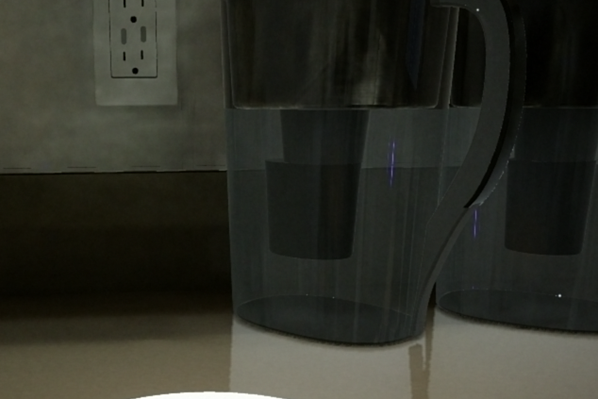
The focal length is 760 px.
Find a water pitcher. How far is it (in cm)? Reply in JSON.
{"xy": [333, 224], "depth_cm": 51.2}
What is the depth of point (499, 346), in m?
0.527
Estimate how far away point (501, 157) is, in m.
0.475
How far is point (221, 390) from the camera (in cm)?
45.0
